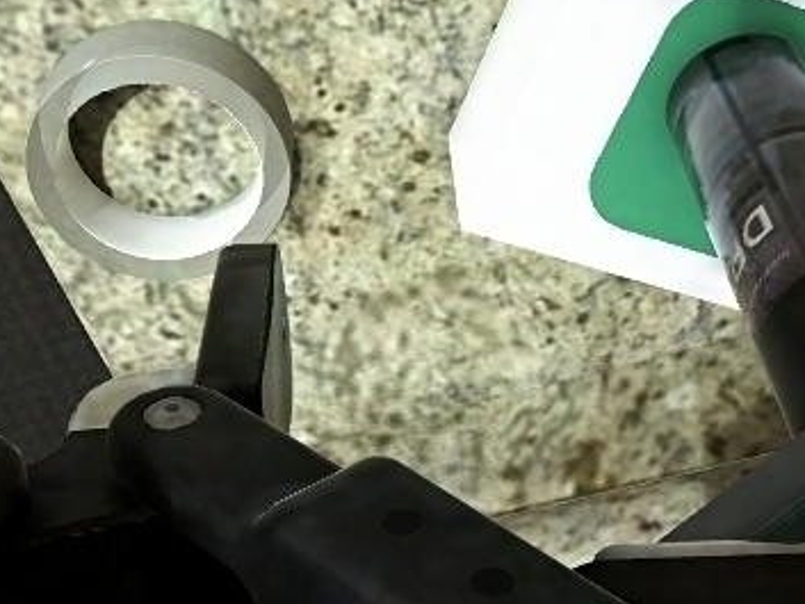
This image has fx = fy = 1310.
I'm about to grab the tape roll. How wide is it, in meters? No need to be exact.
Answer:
0.10
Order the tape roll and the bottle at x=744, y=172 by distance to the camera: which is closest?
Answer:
bottle
